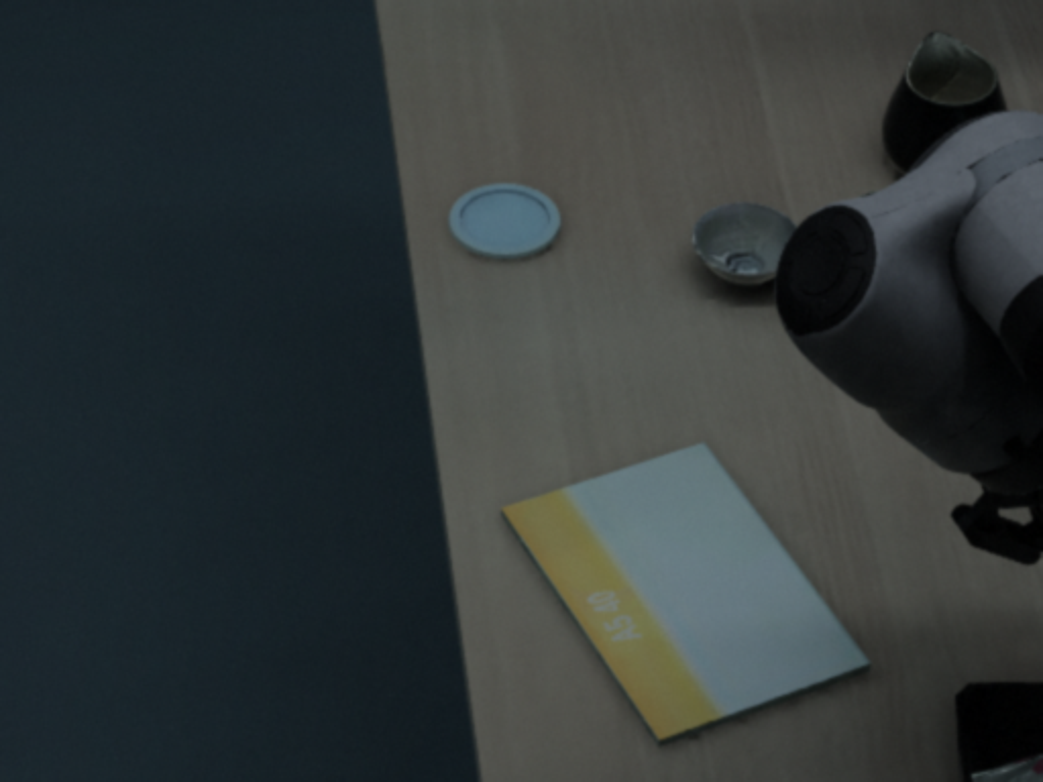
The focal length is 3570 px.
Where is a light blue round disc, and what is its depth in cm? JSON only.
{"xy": [477, 214], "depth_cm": 245.5}
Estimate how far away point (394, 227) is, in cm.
379.6
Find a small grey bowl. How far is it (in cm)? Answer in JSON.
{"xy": [726, 247], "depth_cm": 242.2}
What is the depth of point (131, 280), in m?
3.727
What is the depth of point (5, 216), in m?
3.799
